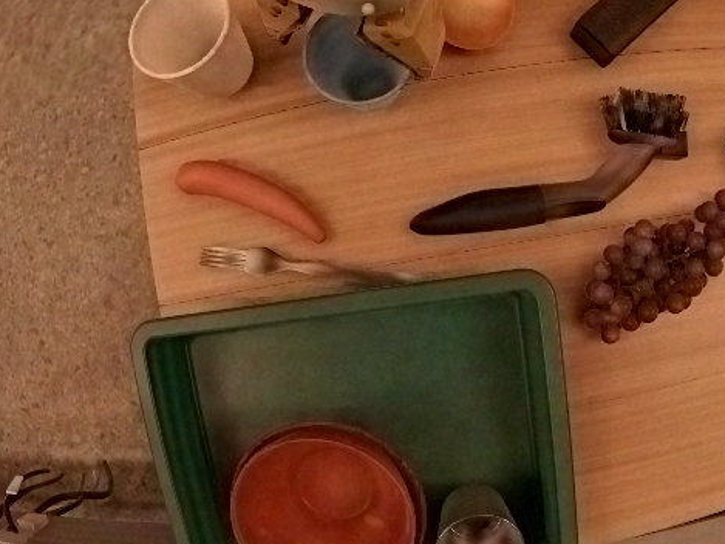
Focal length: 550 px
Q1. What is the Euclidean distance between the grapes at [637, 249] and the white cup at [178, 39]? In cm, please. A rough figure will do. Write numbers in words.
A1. Forty-three centimetres

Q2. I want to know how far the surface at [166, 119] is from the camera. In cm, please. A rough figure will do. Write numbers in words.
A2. Forty-nine centimetres

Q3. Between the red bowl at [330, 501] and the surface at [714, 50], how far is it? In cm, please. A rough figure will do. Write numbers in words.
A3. Fifty-six centimetres

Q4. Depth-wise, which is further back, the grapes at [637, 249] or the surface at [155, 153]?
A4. The surface at [155, 153]

